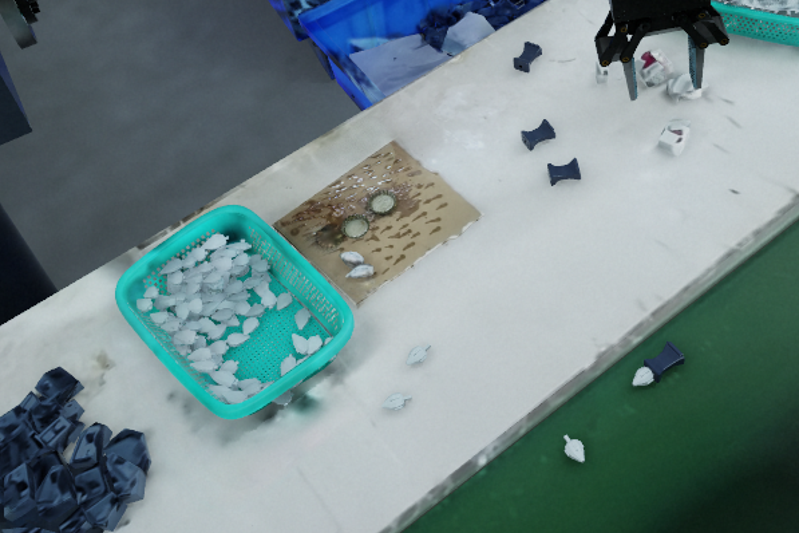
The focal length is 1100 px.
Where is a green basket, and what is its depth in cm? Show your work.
Position in the image: (241, 218)
Opposite edges: (168, 369), (299, 254)
Apparent size = sqrt((299 - 168)^2 + (369 - 254)^2) = 174 px
Real size ≈ 16.2 cm
Depth = focal length * real size / apparent size = 1100 * 16.2 / 174 = 102.4 cm
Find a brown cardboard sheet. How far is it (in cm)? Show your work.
Position in the image: (432, 212)
Opposite edges: (314, 266), (444, 175)
Apparent size = sqrt((444 - 314)^2 + (266 - 175)^2) = 159 px
Real size ≈ 17.3 cm
Depth = focal length * real size / apparent size = 1100 * 17.3 / 159 = 119.7 cm
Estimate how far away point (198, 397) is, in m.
0.99
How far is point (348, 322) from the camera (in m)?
1.03
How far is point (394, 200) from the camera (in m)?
1.19
